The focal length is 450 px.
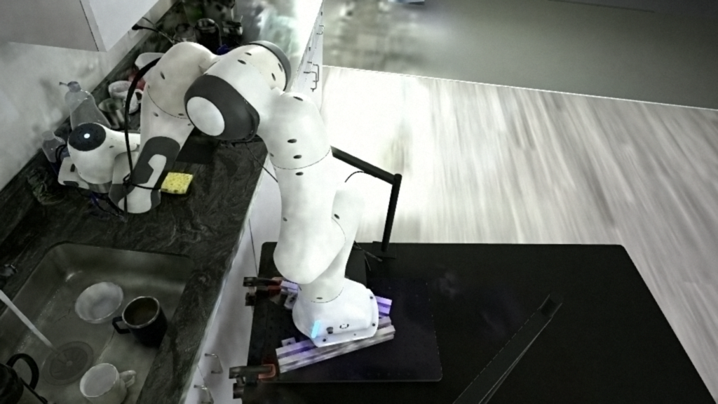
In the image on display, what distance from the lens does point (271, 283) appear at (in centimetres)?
125.8

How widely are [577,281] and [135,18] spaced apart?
145.8 cm

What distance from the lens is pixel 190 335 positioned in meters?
1.051

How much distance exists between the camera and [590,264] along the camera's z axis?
143.9 centimetres

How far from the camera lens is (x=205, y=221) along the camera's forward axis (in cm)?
129.6

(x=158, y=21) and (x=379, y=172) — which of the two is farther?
(x=158, y=21)

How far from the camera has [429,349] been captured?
117.5 cm

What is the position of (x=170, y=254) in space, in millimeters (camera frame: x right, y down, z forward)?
(-512, 142, 1214)

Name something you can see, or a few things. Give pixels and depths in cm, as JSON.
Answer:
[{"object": "dark mug", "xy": [142, 320], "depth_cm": 121.4}, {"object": "white mug", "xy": [106, 378], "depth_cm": 103.7}]

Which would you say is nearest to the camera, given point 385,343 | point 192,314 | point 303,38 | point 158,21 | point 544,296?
point 192,314

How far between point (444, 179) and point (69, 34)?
7.108 ft

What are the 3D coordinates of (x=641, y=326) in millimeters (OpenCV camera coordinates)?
(818, 360, 1291)

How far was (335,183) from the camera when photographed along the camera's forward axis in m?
0.831

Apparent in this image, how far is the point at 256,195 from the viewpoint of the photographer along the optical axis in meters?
1.434

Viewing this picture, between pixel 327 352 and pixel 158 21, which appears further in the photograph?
pixel 158 21

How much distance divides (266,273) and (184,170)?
440 millimetres

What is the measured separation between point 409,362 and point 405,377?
4.1 cm

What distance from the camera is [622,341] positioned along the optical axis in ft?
4.105
